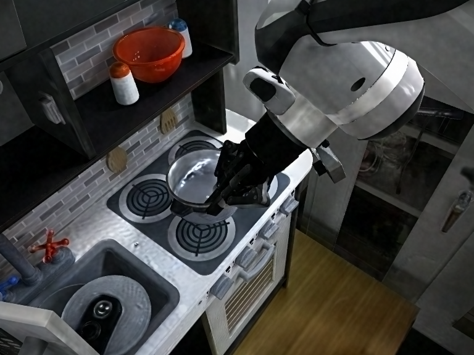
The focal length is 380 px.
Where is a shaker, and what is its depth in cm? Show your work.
Position in the image: (119, 79)
Endpoints: (116, 62), (130, 104)
Size in the image = sqrt((130 - 116)^2 + (104 - 62)^2) = 44 px
True size ≈ 6.3 cm
Distance from the camera = focal length * true size / size in the image = 380 * 6.3 / 44 = 54.4 cm
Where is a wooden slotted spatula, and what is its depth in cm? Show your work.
Position in the image: (168, 115)
Endpoints: (159, 126), (175, 114)
Size in the image = sqrt((175 - 159)^2 + (126 - 114)^2) = 20 px
True size ≈ 4.1 cm
Distance from the camera = focal length * true size / size in the image = 380 * 4.1 / 20 = 77.9 cm
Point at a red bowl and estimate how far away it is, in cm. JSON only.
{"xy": [142, 50], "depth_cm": 61.8}
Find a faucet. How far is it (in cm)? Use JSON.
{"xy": [13, 254], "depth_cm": 52.8}
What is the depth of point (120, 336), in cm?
52.6
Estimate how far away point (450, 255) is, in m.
1.03
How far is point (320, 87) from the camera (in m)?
0.35
